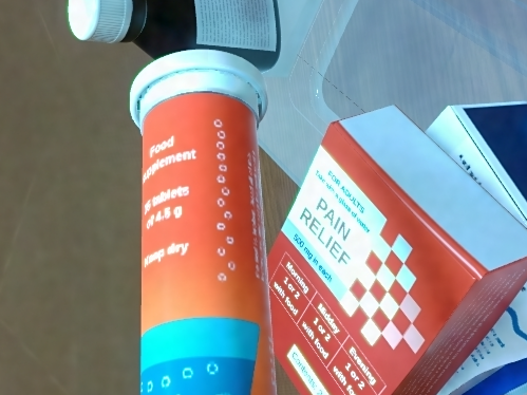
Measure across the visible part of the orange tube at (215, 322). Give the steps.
Actual size ≈ 2.7 cm
Endpoints: (141, 322), (271, 322)
Size in the image = 271 - 141 = 130 px
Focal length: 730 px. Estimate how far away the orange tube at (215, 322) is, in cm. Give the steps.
Distance = focal length × actual size / size in the image = 730 × 2.7 / 130 = 15.2 cm
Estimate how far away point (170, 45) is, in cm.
35.2
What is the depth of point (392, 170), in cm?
21.1
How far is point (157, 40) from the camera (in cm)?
35.1
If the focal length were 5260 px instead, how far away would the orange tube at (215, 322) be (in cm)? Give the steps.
Distance = focal length × actual size / size in the image = 5260 × 2.7 / 130 = 109.2 cm
